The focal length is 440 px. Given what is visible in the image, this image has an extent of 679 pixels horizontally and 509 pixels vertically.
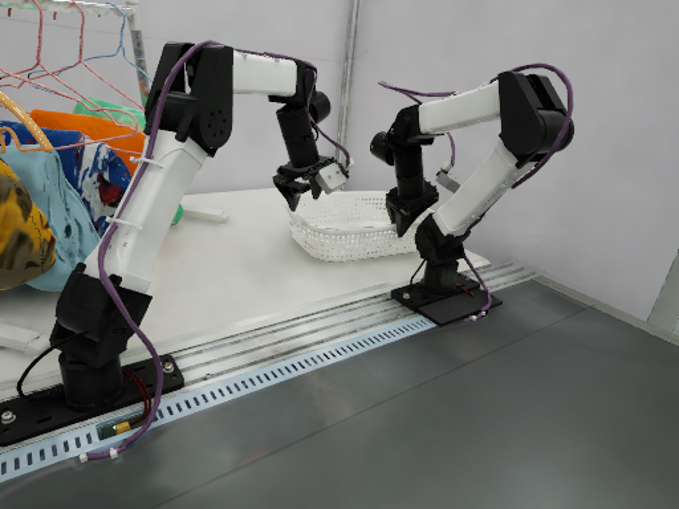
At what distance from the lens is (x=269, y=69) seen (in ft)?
2.168

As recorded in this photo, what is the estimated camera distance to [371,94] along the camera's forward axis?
1410 millimetres

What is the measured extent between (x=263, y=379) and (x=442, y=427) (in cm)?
24.1

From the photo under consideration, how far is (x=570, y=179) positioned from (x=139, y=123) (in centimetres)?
92.0

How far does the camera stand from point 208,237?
3.398ft

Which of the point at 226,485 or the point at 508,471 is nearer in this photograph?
the point at 226,485

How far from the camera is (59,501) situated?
413 mm

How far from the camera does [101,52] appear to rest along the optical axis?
107.0cm

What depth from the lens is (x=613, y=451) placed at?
53.7 cm

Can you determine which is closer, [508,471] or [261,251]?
[508,471]

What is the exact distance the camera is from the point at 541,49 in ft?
3.111

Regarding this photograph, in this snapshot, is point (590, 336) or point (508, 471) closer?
point (508, 471)

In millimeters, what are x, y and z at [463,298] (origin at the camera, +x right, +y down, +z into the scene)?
(242, 87, 856)

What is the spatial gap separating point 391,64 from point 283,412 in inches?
43.77

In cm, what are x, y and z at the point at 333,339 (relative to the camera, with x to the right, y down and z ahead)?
(-1.0, 13.7, 70.3)

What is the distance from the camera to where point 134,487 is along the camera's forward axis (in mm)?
434

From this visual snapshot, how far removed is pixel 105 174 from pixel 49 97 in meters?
0.448
